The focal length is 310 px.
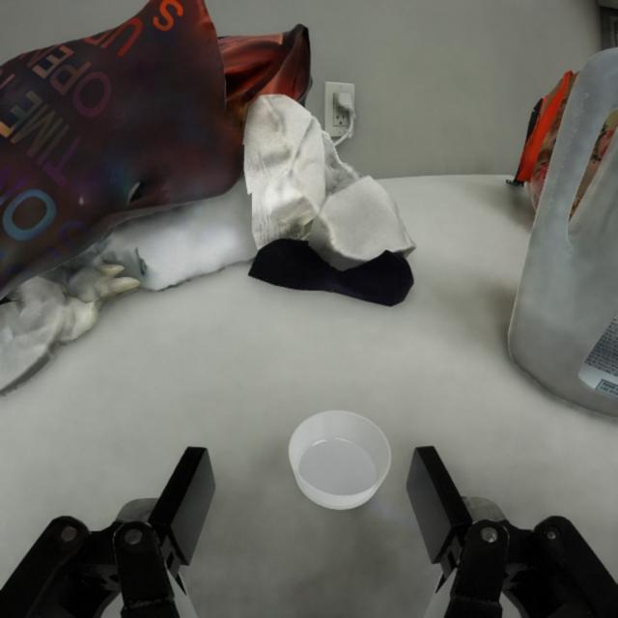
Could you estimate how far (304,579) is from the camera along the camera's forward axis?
0.097 meters

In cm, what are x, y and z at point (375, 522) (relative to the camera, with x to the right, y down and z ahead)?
(3.1, 10.1, 11.8)

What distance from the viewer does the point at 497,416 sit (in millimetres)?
161

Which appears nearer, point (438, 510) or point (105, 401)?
point (438, 510)

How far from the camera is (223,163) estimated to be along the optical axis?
0.220m

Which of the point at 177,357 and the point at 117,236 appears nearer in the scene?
the point at 177,357

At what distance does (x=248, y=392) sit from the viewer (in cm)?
18.5

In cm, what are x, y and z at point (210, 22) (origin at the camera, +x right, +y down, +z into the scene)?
(-6.6, -19.3, 13.5)

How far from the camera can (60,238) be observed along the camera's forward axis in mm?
157

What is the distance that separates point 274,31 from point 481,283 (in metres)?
0.515

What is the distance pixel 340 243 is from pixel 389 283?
5.1 centimetres

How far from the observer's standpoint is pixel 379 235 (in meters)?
0.247

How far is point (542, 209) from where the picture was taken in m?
0.143

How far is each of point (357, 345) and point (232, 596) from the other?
0.582 feet

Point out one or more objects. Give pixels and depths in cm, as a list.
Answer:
- black sock (387, 277): 23.2 cm
- off-white cloth (347, 225): 25.0 cm
- white crumpled cloth (301, 173): 23.1 cm

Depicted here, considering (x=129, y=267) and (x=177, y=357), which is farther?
(x=129, y=267)

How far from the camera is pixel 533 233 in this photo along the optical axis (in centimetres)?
15.6

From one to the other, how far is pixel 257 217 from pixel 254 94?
109 mm
